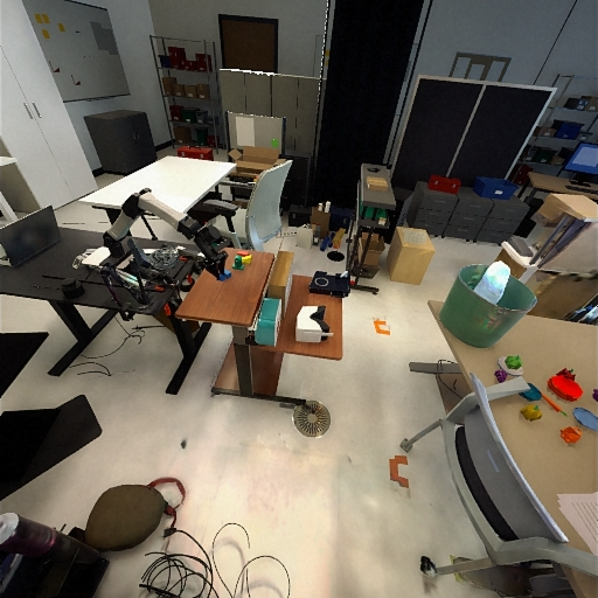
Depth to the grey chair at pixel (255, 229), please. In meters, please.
That's 2.02 metres.

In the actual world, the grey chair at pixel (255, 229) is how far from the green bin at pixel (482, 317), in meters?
About 1.54 metres.

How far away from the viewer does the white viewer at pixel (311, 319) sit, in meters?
Looks like 1.28 metres.

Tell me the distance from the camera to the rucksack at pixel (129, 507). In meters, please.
The camera is 1.17 metres from the rucksack at pixel (129, 507).

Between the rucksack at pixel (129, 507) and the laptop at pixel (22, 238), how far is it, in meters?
Straight line: 1.39 metres.

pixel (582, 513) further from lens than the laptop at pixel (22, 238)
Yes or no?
no

